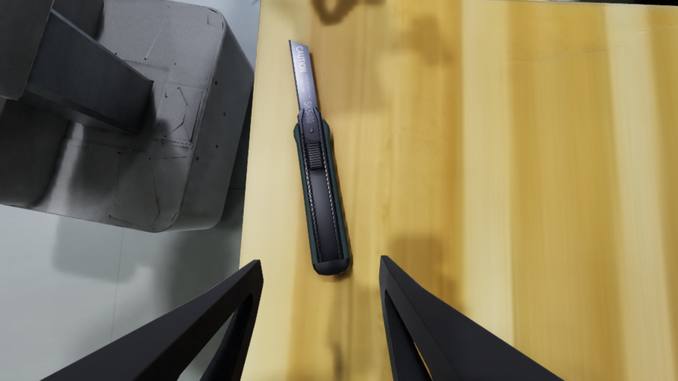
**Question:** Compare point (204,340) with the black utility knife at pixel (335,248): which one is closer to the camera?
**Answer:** Point (204,340).

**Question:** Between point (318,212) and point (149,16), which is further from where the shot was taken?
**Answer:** Point (149,16).

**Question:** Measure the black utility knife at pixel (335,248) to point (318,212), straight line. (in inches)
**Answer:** 1.4 inches.

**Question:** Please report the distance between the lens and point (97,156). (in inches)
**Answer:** 20.8 inches.

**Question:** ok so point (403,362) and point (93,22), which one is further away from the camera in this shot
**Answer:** Point (93,22).

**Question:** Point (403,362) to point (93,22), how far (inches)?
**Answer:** 32.5 inches.

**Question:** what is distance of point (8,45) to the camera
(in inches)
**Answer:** 12.1 inches.

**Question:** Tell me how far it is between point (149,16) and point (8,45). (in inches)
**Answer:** 13.0 inches.

